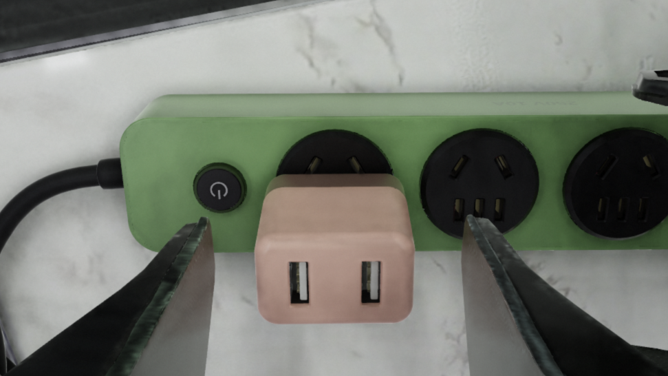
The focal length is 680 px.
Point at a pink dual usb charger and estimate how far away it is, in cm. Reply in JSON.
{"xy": [327, 250], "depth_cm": 16.8}
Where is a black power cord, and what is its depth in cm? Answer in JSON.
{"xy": [40, 193], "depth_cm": 22.7}
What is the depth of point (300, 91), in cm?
23.3
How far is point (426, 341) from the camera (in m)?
0.267
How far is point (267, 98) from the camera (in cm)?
22.7
